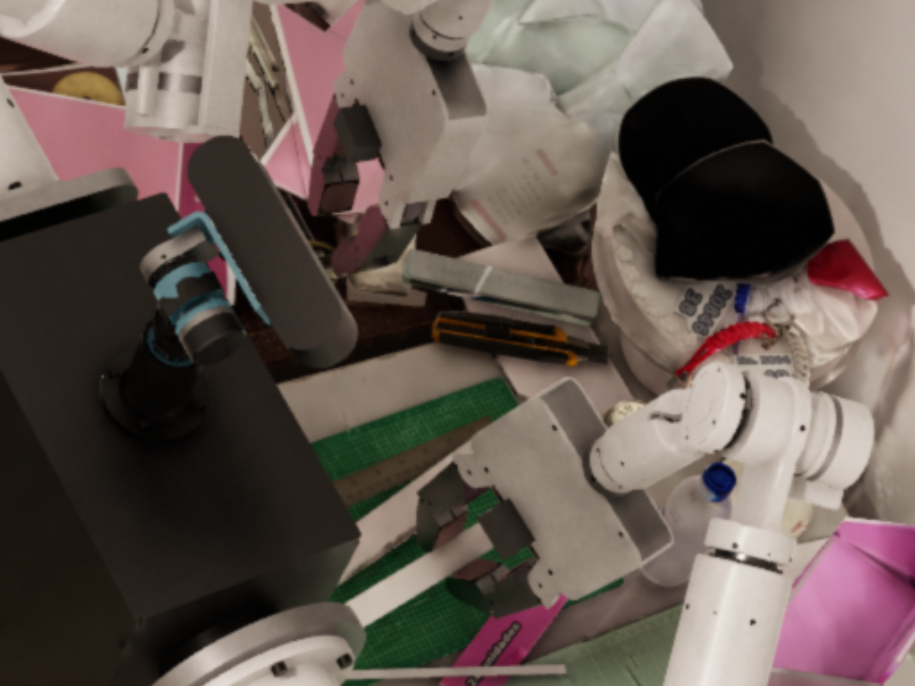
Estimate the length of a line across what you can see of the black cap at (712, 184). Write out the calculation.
True span ≈ 13.9 cm
Opposite edges: (645, 206), (795, 159)
Apparent span = √((795 - 645)² + (206 - 159)²) = 157 px
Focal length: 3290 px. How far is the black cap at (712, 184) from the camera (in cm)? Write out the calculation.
Distance = focal length × true span / apparent span = 3290 × 13.9 / 157 = 291.3 cm
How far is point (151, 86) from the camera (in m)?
2.597
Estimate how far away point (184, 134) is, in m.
2.610
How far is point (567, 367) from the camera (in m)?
2.974
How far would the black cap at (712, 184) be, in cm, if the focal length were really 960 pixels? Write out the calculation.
Distance = focal length × true span / apparent span = 960 × 13.9 / 157 = 85.0 cm
